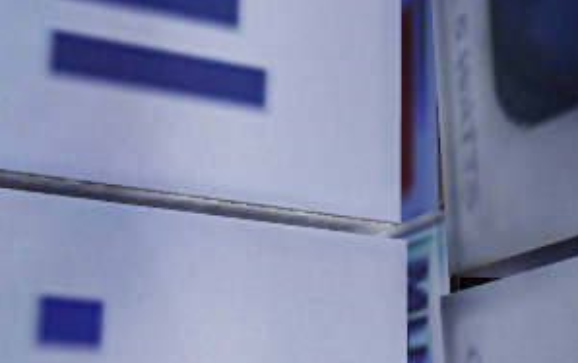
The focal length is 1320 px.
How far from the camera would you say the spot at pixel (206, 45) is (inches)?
7.7 inches
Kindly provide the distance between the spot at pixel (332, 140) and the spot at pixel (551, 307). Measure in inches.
1.8 inches
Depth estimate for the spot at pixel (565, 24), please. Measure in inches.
7.2 inches
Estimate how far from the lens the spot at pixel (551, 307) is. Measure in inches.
7.0 inches
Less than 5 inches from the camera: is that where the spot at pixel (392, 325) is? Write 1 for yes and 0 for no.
0
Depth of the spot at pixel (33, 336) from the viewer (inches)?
6.9 inches
